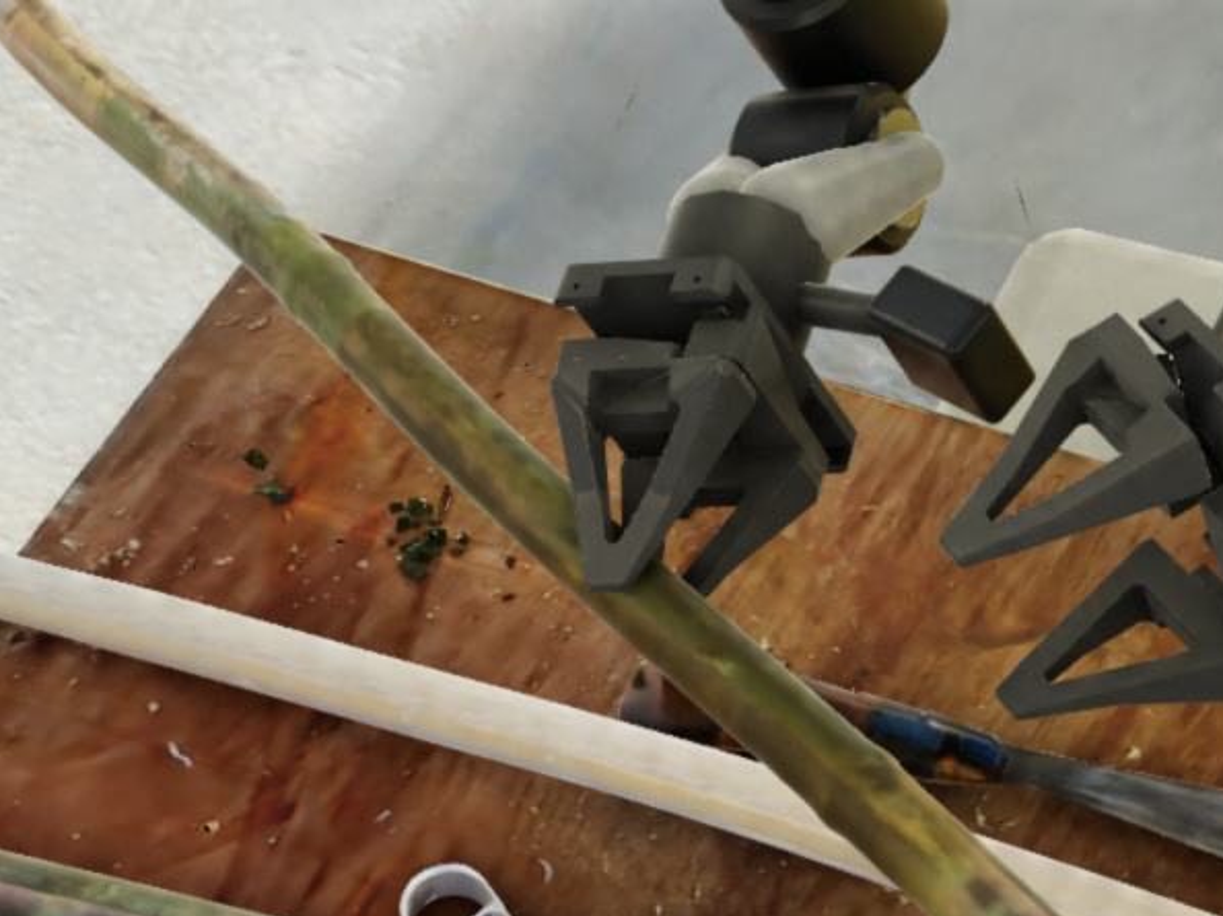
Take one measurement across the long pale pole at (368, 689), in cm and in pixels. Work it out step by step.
Real size ≈ 2.6 cm
Edge pixels: (359, 722), (379, 654)
Size in pixels = √((379 − 359)² + (722 − 654)²) = 71 px
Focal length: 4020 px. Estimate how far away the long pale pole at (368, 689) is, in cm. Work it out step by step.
Depth = focal length × real size / size in pixels = 4020 × 2.6 / 71 = 147.2 cm
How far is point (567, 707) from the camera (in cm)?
145.8
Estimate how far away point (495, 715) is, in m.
1.46
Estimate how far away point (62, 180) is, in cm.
274.2
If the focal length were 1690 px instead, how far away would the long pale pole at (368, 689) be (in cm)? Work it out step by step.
Depth = focal length × real size / size in pixels = 1690 × 2.6 / 71 = 61.9 cm
